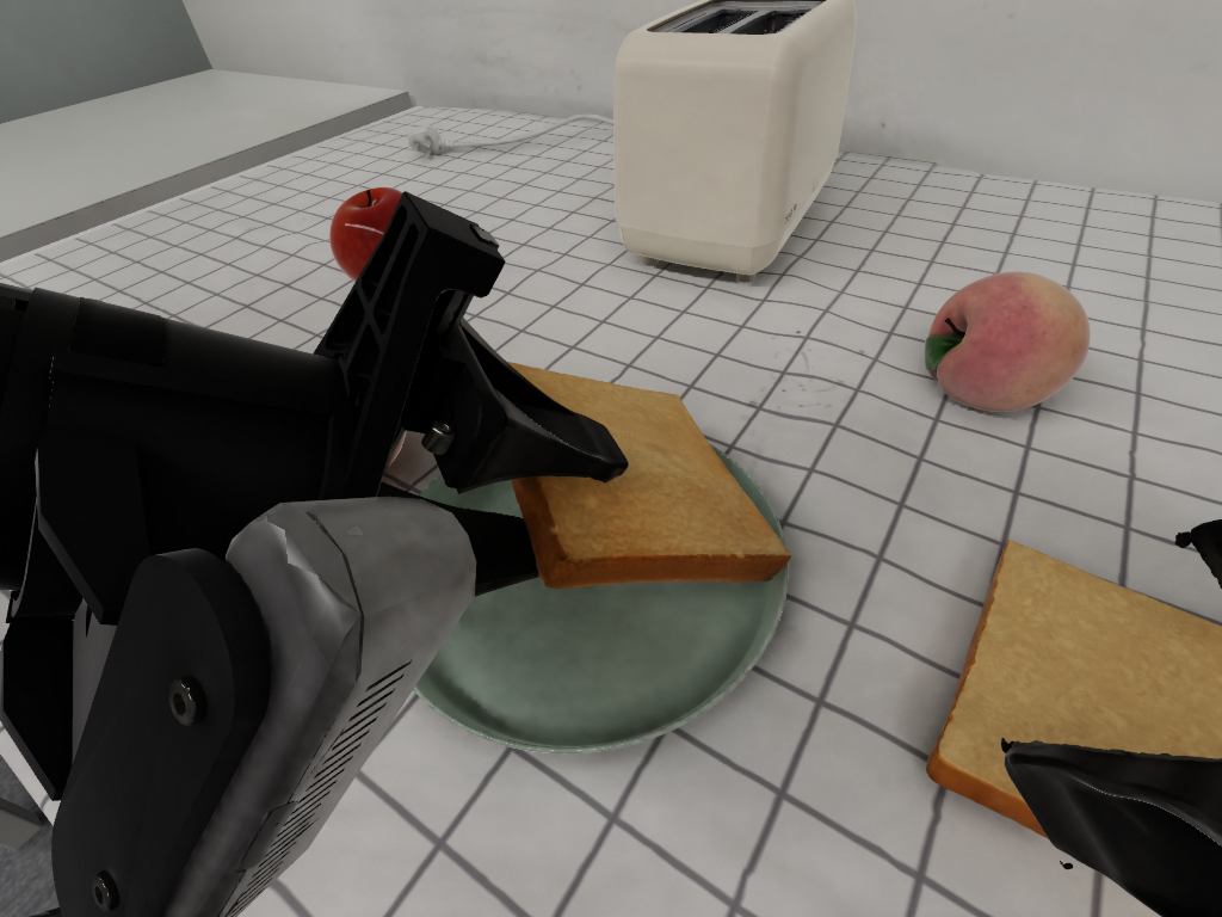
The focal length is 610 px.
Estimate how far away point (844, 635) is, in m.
0.262
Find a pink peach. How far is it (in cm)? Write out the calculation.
Position in the image: (1000, 357)
Opposite edges: (966, 286), (1049, 397)
Apparent size = √((1049 - 966)² + (397 - 286)²) = 139 px
Actual size ≈ 7.5 cm
Distance from the camera = focal length × actual size / apparent size = 610 × 7.5 / 139 = 32.9 cm
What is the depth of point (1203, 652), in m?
0.229
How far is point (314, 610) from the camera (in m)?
0.063
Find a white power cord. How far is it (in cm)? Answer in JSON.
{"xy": [427, 142], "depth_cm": 74.8}
